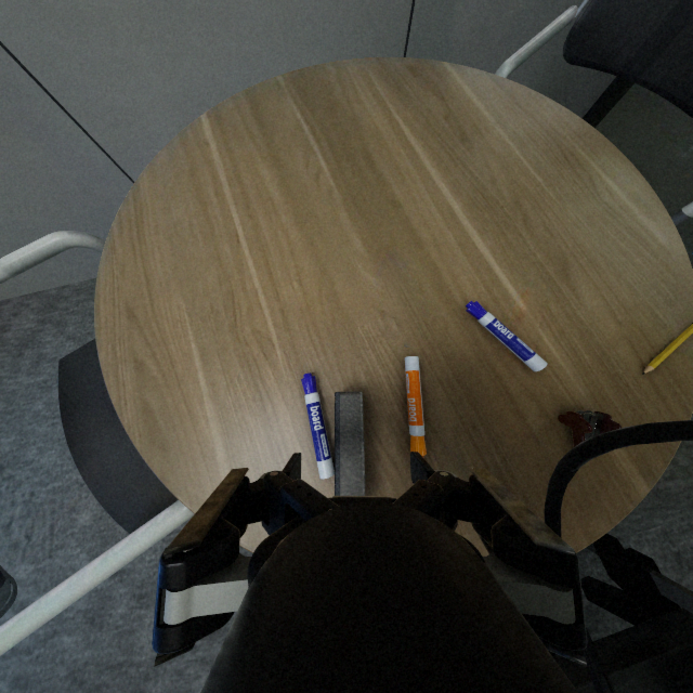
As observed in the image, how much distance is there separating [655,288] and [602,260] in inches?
3.10

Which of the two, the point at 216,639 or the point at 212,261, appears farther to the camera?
the point at 216,639

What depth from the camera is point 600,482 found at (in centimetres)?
25.6

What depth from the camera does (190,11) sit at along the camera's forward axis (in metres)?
0.525

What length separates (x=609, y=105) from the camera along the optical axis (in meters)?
0.998

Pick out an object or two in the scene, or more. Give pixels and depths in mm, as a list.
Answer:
- blue marker [322, 437]: 254 mm
- orange marker [413, 361]: 276 mm
- grey block [348, 475]: 213 mm
- yellow pencil [650, 367]: 284 mm

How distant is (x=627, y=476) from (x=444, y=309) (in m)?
0.286

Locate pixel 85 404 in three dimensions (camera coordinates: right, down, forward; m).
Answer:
(-0.634, 0.140, 0.531)

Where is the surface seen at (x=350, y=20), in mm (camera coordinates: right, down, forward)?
(10, -896, 602)

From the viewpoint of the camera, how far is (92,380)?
21.54 inches

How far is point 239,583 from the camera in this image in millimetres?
73

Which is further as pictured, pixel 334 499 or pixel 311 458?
pixel 311 458

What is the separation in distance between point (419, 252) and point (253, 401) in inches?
12.60

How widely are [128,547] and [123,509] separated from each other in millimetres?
313

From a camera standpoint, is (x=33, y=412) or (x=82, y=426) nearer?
(x=82, y=426)

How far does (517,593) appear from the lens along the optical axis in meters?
0.072

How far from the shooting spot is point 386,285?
1.060 feet

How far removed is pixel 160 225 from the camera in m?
0.352
